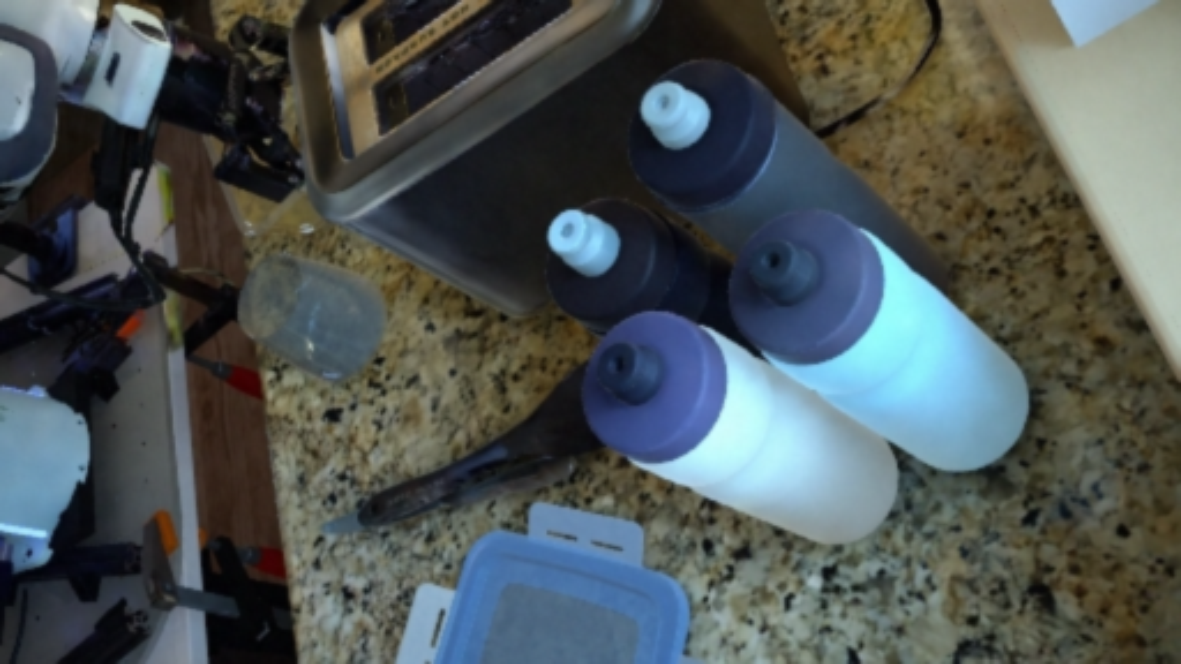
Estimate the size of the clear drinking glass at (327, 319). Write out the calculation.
Real size ≈ 10.9 cm
Endpoints: (247, 279), (380, 346)
Size in pixels = √((380 − 247)² + (346 − 279)²) = 149 px
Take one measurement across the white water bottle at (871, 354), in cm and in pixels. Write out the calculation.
Real size ≈ 7.1 cm
Endpoints: (836, 407), (923, 279)
Size in pixels = √((923 − 836)² + (407 − 279)²) = 155 px
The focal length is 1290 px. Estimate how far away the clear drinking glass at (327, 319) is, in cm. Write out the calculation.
Distance from the camera = focal length × real size / size in pixels = 1290 × 10.9 / 149 = 94.4 cm
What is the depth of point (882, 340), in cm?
53.8
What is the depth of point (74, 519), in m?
1.192
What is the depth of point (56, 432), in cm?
120.9
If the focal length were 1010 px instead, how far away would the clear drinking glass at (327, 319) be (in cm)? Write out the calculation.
Distance from the camera = focal length × real size / size in pixels = 1010 × 10.9 / 149 = 73.9 cm
